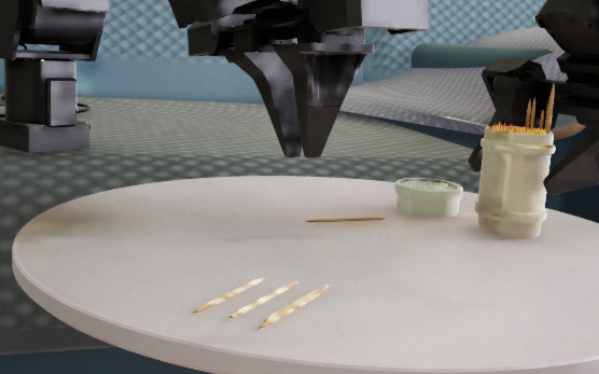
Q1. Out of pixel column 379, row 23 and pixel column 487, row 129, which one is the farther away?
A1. pixel column 487, row 129

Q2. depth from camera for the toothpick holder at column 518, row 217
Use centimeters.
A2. 49

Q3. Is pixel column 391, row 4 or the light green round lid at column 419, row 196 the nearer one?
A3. pixel column 391, row 4

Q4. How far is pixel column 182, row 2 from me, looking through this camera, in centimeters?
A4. 44

